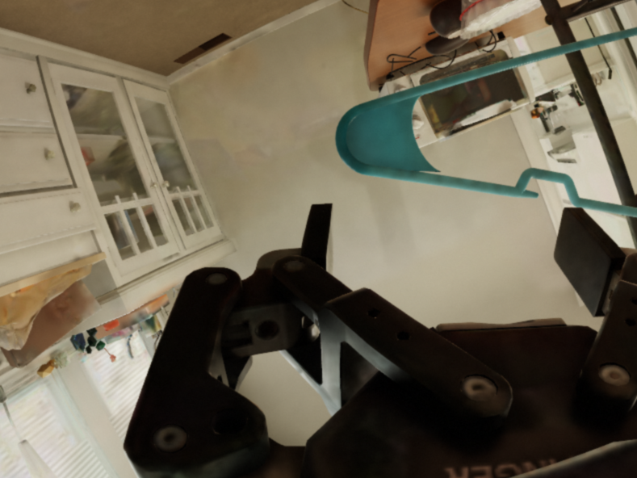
- The blue clothes hanger at [379, 140] and the drawer at [7, 167]: distance?
- My estimate is 138.5 cm.
- From where this photo was taken, how far away is the blue clothes hanger at [379, 140]?
- The depth is 23.9 cm.
- Estimate how far the cupboard door at [114, 175] lies from the point at [383, 352] in the physical scene.
- Just about 192.6 cm.
- The point at [324, 280] to the point at [570, 349], how far?
- I'd say 5.6 cm.
- Tell me how far it is between the point at [416, 356] and the point at [480, 111].
- Somewhere around 110.2 cm.
- What's the range from the camera to the cupboard door at [114, 175]?
- That's 180.2 cm.
- Identify the one closer to the camera: the point at [570, 349] or the point at [5, 29].
- The point at [570, 349].
- Depth of the drawer at [7, 167] from the viewer?
- The camera is 122.5 cm from the drawer at [7, 167].
